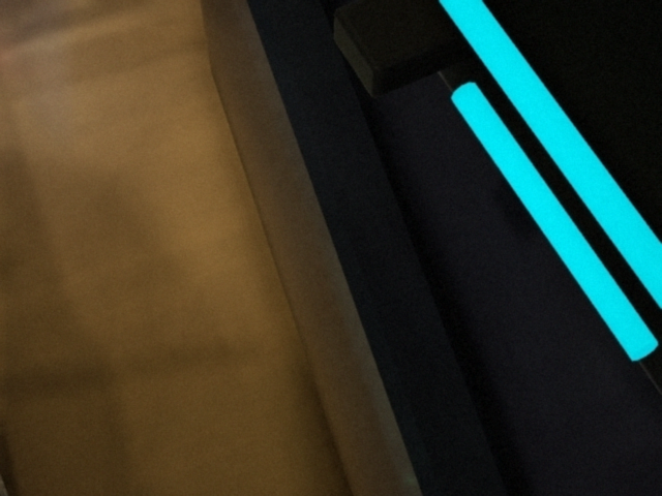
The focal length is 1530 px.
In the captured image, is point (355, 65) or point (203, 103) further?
point (203, 103)

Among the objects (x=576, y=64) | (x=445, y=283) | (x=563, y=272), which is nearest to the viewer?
(x=576, y=64)

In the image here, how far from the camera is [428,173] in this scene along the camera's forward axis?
0.320m

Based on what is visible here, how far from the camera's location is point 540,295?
0.290 m

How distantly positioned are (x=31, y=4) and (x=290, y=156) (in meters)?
0.236

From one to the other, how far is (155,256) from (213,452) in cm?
7.1

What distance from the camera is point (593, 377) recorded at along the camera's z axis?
0.278m

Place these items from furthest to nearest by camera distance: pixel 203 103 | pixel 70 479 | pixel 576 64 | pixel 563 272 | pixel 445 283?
pixel 203 103 > pixel 70 479 > pixel 445 283 > pixel 563 272 > pixel 576 64

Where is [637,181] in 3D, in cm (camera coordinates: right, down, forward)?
(4.7, -1.0, 23.2)

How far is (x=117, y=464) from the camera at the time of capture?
0.461 m

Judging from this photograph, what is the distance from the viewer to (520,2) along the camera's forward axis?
24.7 centimetres

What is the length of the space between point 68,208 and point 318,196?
0.202 meters

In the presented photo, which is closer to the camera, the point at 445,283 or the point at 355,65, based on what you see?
the point at 355,65

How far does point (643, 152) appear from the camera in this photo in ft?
0.764

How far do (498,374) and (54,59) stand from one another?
11.21 inches

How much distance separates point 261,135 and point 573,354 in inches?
6.75

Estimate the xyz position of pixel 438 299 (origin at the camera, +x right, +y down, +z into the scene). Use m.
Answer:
(0.022, 0.010, 0.311)

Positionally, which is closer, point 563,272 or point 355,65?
point 355,65

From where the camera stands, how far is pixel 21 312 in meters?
0.486

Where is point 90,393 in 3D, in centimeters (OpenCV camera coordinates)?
(-7.4, 4.5, 47.2)

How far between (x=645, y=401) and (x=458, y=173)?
0.068 meters

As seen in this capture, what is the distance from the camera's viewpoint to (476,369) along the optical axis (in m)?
0.305

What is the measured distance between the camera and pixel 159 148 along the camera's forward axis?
1.699ft
